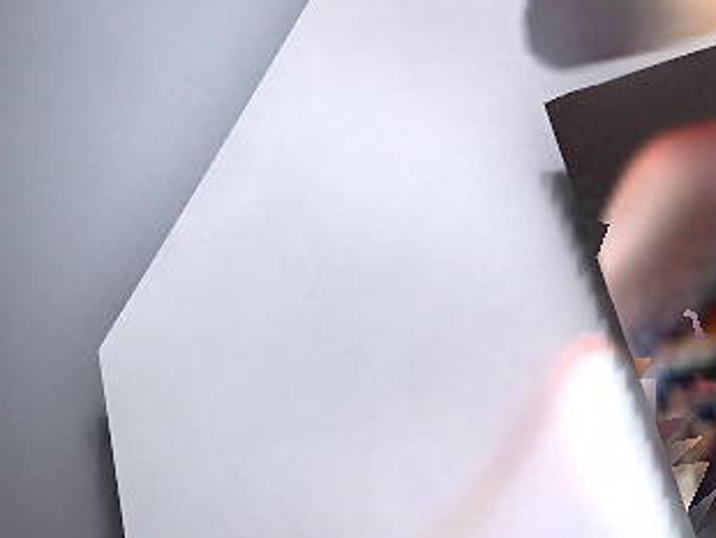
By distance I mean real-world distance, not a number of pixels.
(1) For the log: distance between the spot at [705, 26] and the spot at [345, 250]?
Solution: ~5.5 cm
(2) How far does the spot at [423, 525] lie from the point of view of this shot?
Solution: ~50.0 cm
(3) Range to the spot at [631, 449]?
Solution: ~50.1 cm
